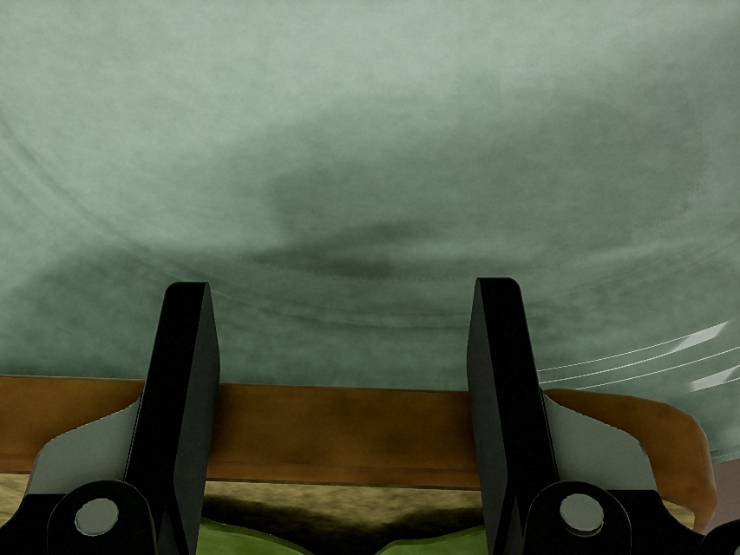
* **estimated 3D distance, point (361, 67) to point (210, 371):** 52 mm
* **point (297, 226) or point (50, 115) farther away:** Point (297, 226)
* **viewer distance to point (118, 431):** 121 mm
* **point (270, 215) depth estimate:** 160 mm
* **depth at point (210, 371):** 143 mm
* **point (374, 64) range from camera:** 129 mm
* **sensor-to-point (361, 67) distance:** 129 mm
